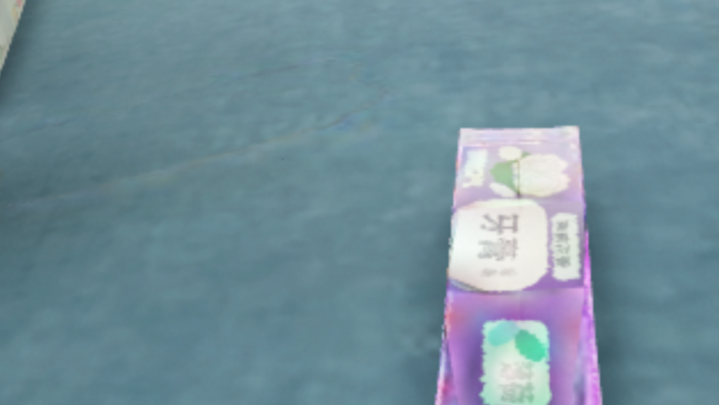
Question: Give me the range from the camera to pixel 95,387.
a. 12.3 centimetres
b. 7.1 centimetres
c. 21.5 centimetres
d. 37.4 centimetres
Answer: d. 37.4 centimetres

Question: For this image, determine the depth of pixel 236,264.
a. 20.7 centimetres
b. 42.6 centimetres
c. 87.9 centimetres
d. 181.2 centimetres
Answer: b. 42.6 centimetres

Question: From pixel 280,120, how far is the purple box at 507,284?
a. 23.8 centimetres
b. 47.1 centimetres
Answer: a. 23.8 centimetres

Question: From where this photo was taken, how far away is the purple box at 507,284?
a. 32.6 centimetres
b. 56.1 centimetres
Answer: a. 32.6 centimetres

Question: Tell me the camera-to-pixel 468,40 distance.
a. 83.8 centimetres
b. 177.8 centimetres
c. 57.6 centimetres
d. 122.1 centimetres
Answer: c. 57.6 centimetres

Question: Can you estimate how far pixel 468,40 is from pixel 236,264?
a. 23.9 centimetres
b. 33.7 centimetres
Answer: a. 23.9 centimetres

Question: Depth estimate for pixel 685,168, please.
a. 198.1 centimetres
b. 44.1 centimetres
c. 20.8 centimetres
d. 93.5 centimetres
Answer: b. 44.1 centimetres

